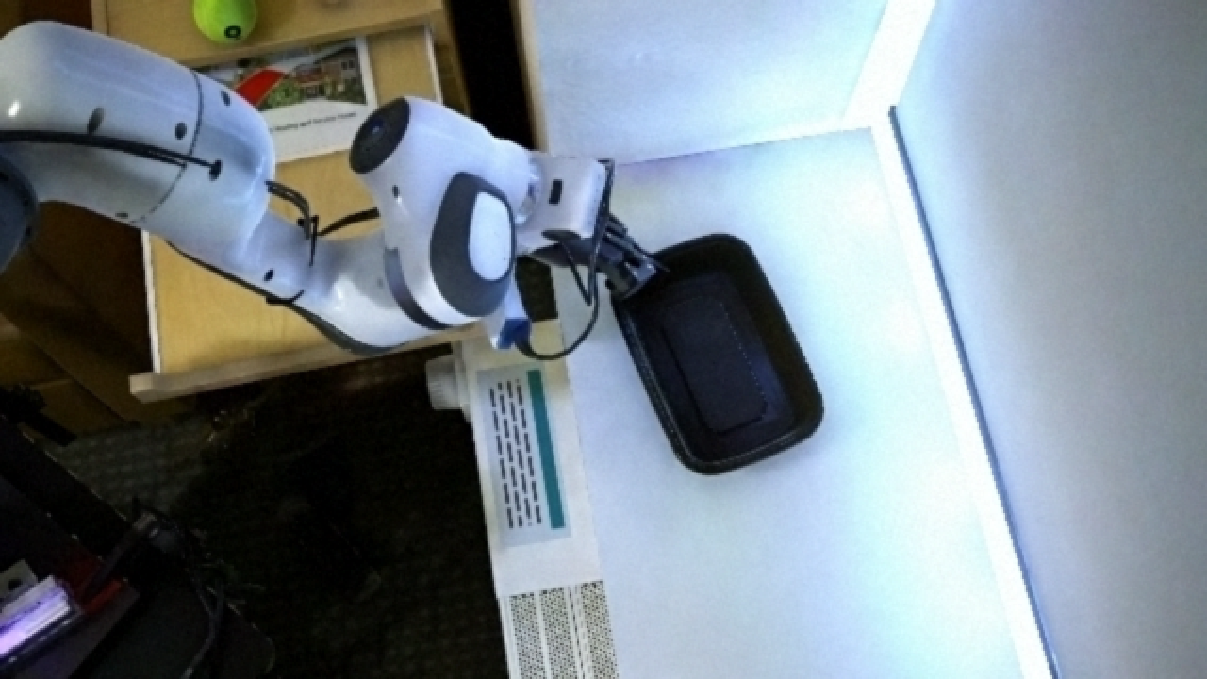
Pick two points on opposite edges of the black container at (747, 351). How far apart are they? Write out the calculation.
Real span ≈ 22.6 cm
Edges: (669, 247), (763, 459)
Span in pixels = sqrt((763 - 669)^2 + (459 - 247)^2) = 232 px
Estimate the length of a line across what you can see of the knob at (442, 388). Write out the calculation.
Real span ≈ 5.7 cm
Edges: (438, 358), (445, 409)
Span in pixels = sqrt((445 - 438)^2 + (409 - 358)^2) = 51 px
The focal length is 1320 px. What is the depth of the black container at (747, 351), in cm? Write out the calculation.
Depth = focal length * real span / span in pixels = 1320 * 22.6 / 232 = 128.6 cm
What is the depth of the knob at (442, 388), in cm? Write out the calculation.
Depth = focal length * real span / span in pixels = 1320 * 5.7 / 51 = 147.5 cm
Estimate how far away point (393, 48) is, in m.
1.512
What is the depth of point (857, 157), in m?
1.361
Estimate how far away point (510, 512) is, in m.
1.403
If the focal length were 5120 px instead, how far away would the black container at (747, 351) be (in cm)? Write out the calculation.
Depth = focal length * real span / span in pixels = 5120 * 22.6 / 232 = 498.8 cm
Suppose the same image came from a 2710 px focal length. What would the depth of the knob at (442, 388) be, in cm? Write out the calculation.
Depth = focal length * real span / span in pixels = 2710 * 5.7 / 51 = 302.9 cm
